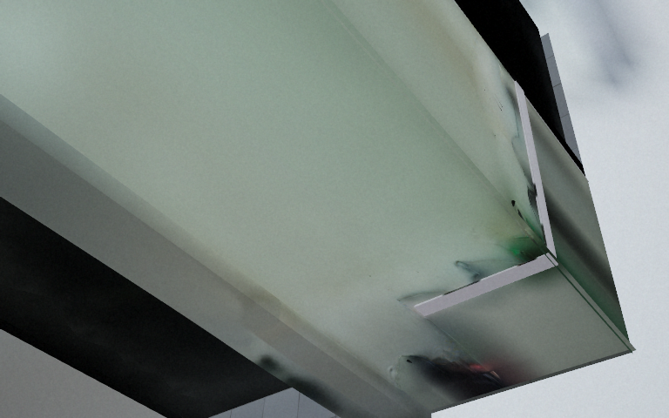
Find the real distance, not the image one, between the spot at pixel (x=132, y=314) and the spot at pixel (x=250, y=363). (in metres) Use a full sentence.
=> The distance separating the spot at pixel (x=132, y=314) and the spot at pixel (x=250, y=363) is roughly 0.77 m.
Is the spot at pixel (x=549, y=124) nearer to the point the photo was taken from than the spot at pixel (x=250, y=363)? Answer yes or no.
=> yes
If I'm looking through this camera, how far away is the spot at pixel (x=54, y=266), in metres? Use a full sentence.
=> The image puts the spot at pixel (x=54, y=266) at a depth of 3.75 m.
how far away is the spot at pixel (x=540, y=102) from the camera in this shot
(in metres) Use a full sentence.
=> The spot at pixel (x=540, y=102) sits 4.10 m from the camera.
Depth reading at the spot at pixel (x=132, y=314), in metres? Use a full sentence.
=> The depth at the spot at pixel (x=132, y=314) is 4.04 m.
